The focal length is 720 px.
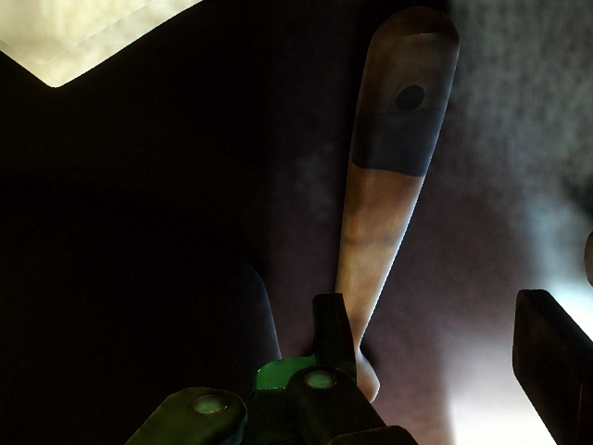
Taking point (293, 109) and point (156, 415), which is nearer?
point (156, 415)

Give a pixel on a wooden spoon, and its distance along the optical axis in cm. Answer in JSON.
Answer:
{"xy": [387, 173], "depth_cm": 19.8}

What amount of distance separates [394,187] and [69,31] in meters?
0.095

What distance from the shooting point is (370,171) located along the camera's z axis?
0.641 ft

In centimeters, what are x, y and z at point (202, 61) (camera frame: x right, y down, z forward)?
(-2.2, -3.8, 17.3)

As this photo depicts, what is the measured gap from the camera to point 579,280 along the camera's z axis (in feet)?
0.959

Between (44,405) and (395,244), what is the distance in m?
0.117

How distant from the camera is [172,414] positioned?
11.3 centimetres

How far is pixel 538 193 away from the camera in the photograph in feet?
0.760

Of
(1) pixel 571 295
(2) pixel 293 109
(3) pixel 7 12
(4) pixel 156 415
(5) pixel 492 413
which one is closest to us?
(4) pixel 156 415

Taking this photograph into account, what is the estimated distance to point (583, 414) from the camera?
13.3cm

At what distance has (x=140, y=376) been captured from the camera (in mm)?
190

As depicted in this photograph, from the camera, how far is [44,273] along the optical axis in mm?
196

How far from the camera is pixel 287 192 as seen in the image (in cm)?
22.4

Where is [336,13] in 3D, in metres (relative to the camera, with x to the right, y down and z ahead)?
(0.009, -0.046, 0.161)

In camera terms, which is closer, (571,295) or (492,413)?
(571,295)

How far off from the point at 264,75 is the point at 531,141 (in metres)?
0.082

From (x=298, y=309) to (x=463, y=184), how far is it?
0.347ft
